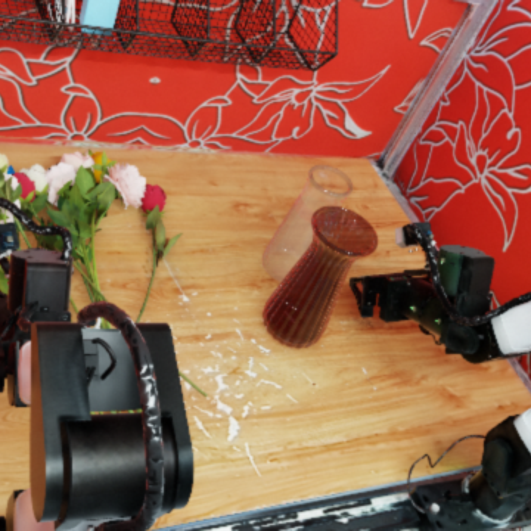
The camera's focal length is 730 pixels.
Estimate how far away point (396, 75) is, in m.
1.443
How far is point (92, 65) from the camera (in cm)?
121.7
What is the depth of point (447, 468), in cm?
103.0
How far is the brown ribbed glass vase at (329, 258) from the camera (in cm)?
108.5
